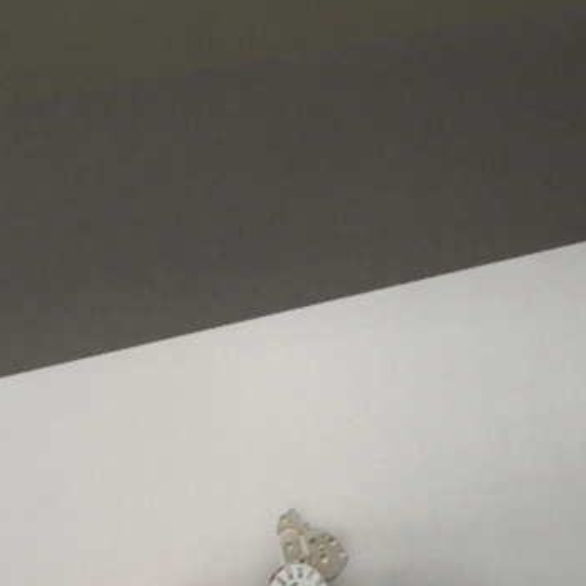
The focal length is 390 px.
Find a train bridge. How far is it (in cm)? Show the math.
Location: (329, 564)
Edge pixels: (278, 534), (343, 569)
Apparent size = √((343 − 278)² + (569 − 534)²) = 74 px
Real size ≈ 2.1 cm
Depth = focal length × real size ÷ apparent size = 390 × 2.1 ÷ 74 = 11.1 cm
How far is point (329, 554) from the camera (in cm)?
11.1
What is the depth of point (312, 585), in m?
0.11
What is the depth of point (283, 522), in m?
0.11
